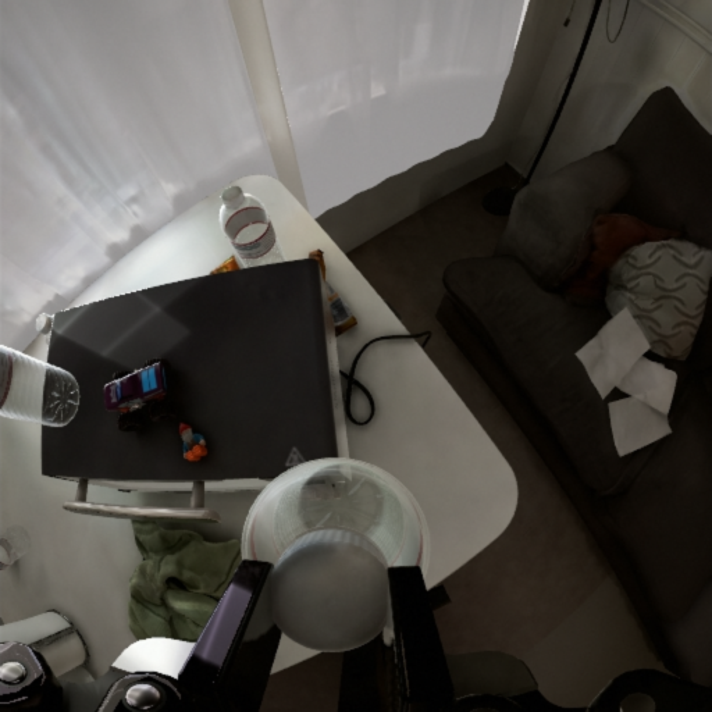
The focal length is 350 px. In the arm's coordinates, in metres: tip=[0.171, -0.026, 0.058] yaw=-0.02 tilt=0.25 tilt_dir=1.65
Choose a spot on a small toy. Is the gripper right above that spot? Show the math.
Small toy: pixel (198, 441)
Where the gripper would land: (336, 581)
Error right in the image ≈ -0.136 m
Error up in the image ≈ 0.038 m
Image right, in the arm's axes = (cos(yaw), sin(yaw)) = (cos(-0.02), sin(-0.02)) = (1.000, -0.020)
Image up, in the arm's axes = (-sin(yaw), cos(yaw)) = (0.020, 1.000)
Move = error right × image right + error up × image up = -0.136 × (1.000, -0.020) + 0.038 × (0.020, 1.000) = (-0.135, 0.041) m
New position = tip + move = (0.171, -0.026) + (-0.135, 0.041) = (0.036, 0.015) m
Length of the move = √((-0.135)² + 0.041²) = 0.141 m
Lined up (within 0.02 m)? 0.141 ≥ 0.02, so no
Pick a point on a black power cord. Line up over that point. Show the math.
Black power cord: pixel (348, 406)
Where the gripper would land: (336, 581)
Error right in the image ≈ -0.015 m (as if seen from straight overhead; perspective puts the point's pixel right of the landing spot)
Error up in the image ≈ 0.098 m
Image right, in the arm's axes = (cos(yaw), sin(yaw)) = (cos(-0.02), sin(-0.02)) = (1.000, -0.020)
Image up, in the arm's axes = (-sin(yaw), cos(yaw)) = (0.020, 1.000)
Move = error right × image right + error up × image up = -0.015 × (1.000, -0.020) + 0.098 × (0.020, 1.000) = (-0.013, 0.098) m
New position = tip + move = (0.171, -0.026) + (-0.013, 0.098) = (0.158, 0.072) m
Length of the move = √((-0.013)² + 0.098²) = 0.099 m
Lined up already (within 0.02 m)? 0.099 ≥ 0.02, so no
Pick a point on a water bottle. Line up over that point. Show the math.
Water bottle: pixel (45, 385)
Where the gripper would land: (336, 581)
Error right in the image ≈ -0.295 m
Error up in the image ≈ 0.072 m
Image right, in the arm's axes = (cos(yaw), sin(yaw)) = (cos(-0.02), sin(-0.02)) = (1.000, -0.020)
Image up, in the arm's axes = (-sin(yaw), cos(yaw)) = (0.020, 1.000)
Move = error right × image right + error up × image up = -0.295 × (1.000, -0.020) + 0.072 × (0.020, 1.000) = (-0.294, 0.078) m
New position = tip + move = (0.171, -0.026) + (-0.294, 0.078) = (-0.123, 0.052) m
Length of the move = √((-0.294)² + 0.078²) = 0.304 m
Lined up already (within 0.02 m)? 0.304 ≥ 0.02, so no
